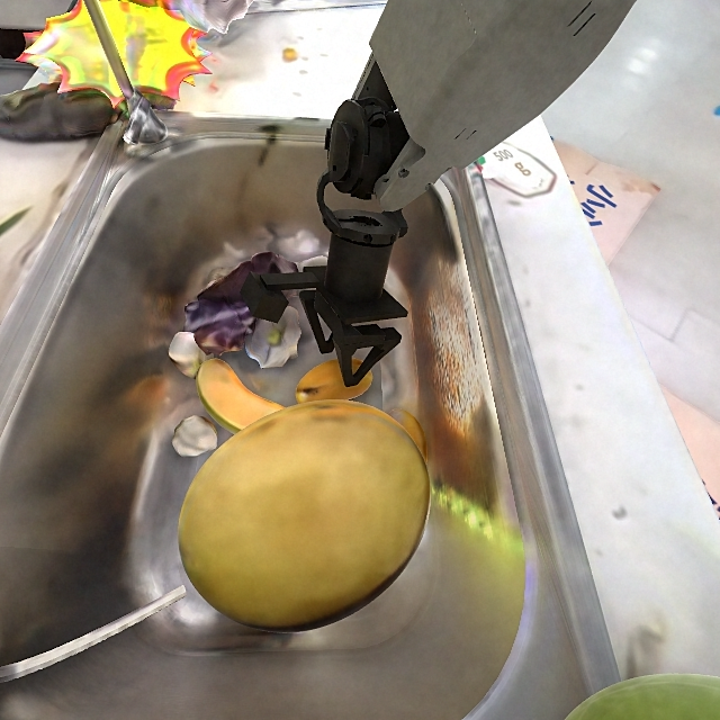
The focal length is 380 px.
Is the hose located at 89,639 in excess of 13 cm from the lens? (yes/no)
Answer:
Yes.
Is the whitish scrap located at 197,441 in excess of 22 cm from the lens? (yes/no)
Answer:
Yes.
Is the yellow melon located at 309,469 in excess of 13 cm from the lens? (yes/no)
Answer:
Yes.
